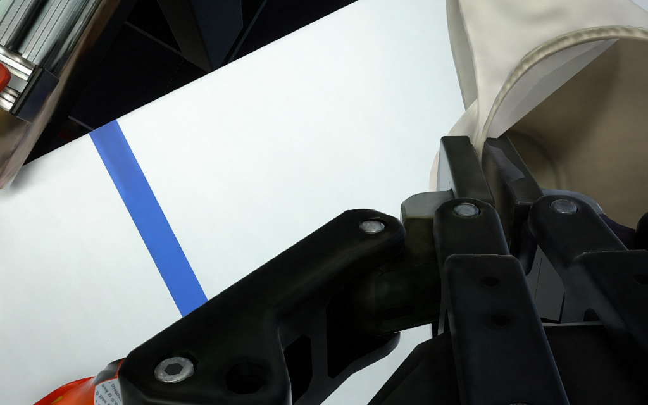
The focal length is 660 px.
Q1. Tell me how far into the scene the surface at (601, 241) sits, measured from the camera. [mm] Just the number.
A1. 113

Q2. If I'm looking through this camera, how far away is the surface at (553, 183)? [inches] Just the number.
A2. 10.3

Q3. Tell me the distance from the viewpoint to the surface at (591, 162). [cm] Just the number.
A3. 24.5

